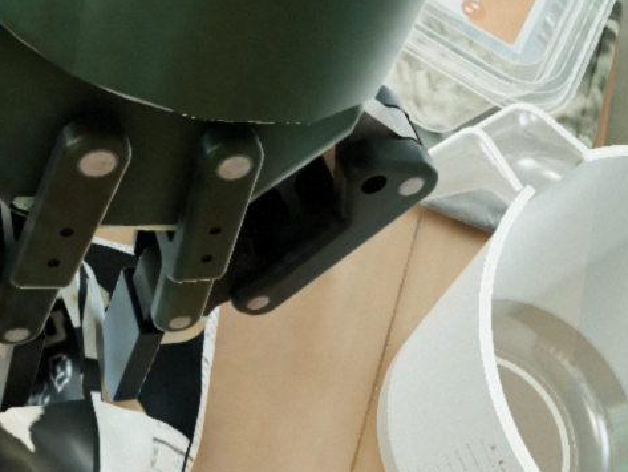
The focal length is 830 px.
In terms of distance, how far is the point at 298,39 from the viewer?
106 mm

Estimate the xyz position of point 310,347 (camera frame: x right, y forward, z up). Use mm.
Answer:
(-2, 337, -45)

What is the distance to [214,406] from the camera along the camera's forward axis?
0.315 metres

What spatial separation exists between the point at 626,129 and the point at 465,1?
0.665 ft

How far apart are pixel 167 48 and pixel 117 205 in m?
0.061

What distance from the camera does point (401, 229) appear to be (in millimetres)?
374

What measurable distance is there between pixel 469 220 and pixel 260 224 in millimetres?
185

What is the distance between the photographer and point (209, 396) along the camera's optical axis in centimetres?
31.6

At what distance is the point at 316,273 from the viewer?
198mm

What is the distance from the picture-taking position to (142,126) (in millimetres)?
145

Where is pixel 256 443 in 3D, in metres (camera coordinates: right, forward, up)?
(-0.022, 0.313, -0.079)

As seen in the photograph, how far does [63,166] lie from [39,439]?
80 mm

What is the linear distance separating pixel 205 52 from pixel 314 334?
0.244m

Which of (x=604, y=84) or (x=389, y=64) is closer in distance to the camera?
(x=389, y=64)

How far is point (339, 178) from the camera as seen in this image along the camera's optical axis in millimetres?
180

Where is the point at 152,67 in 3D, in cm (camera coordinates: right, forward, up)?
(-2.1, 10.6, 2.2)

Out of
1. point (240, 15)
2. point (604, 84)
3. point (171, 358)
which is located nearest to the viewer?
point (240, 15)

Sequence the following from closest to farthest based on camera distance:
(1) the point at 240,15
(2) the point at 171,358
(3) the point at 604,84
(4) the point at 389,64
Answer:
1. (1) the point at 240,15
2. (4) the point at 389,64
3. (2) the point at 171,358
4. (3) the point at 604,84

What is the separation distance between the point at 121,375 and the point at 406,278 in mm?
176

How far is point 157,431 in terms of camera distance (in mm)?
214

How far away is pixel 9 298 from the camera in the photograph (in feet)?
0.546

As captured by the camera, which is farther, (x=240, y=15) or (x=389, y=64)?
(x=389, y=64)
